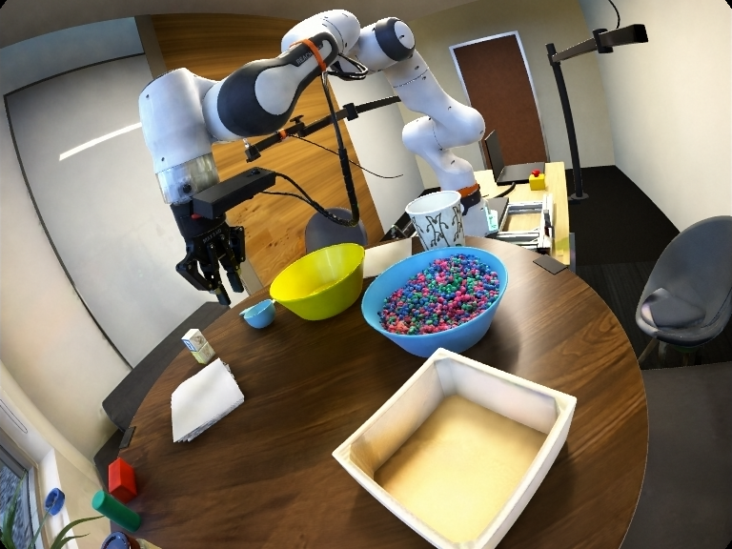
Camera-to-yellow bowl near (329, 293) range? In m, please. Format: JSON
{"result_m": 0.447}
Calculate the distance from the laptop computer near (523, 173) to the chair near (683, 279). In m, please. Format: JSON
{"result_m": 0.915}
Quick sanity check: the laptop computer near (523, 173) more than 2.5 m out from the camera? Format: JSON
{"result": false}
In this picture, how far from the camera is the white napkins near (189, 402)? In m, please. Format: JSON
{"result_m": 0.391}
